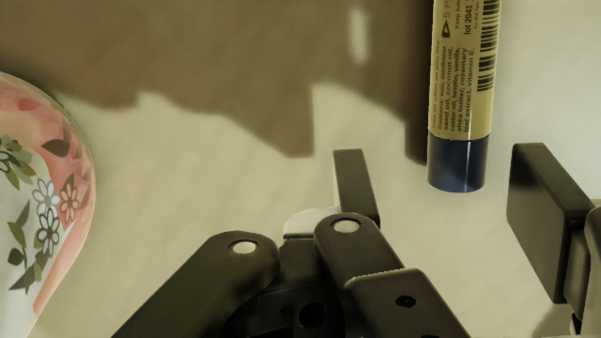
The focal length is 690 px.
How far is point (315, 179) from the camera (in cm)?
19.6
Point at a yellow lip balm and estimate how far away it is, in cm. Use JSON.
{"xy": [454, 27], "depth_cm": 16.4}
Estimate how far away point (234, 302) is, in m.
0.11
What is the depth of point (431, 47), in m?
0.18
